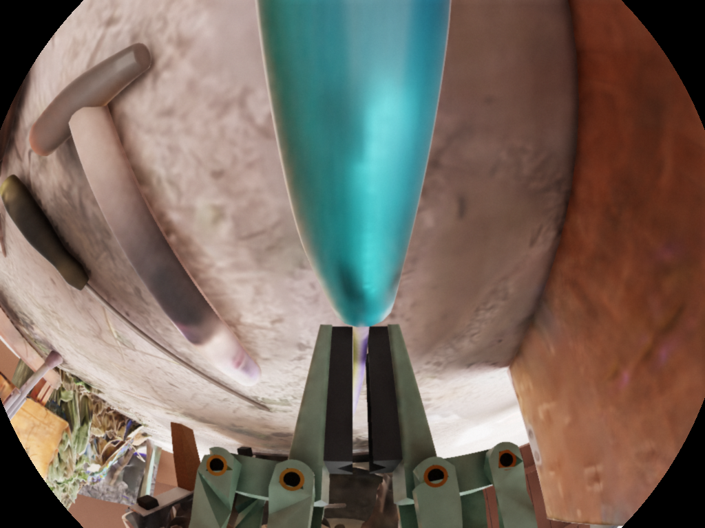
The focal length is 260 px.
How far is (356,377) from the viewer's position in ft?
0.364

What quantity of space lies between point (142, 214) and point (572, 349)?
30.2 centimetres

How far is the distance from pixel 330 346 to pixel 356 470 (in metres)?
0.777

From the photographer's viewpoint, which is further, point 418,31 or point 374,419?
point 374,419

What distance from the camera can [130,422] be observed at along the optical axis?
1.931ft

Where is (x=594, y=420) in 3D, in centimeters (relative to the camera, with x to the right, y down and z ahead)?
(18.2, 11.8, 10.8)

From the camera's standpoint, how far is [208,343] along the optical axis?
14.1 cm

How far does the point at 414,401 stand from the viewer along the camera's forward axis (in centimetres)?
6.7

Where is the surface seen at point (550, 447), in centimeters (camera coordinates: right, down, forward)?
(20.7, 19.2, 16.6)

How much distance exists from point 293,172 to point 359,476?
33.56 inches

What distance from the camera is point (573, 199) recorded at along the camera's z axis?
4.93 inches

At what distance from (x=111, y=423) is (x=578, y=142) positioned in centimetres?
122.1

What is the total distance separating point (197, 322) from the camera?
132mm

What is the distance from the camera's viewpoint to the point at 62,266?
0.391 feet

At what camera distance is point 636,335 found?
0.256 feet

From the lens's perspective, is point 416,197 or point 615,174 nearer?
point 416,197

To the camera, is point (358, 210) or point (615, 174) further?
point (615, 174)
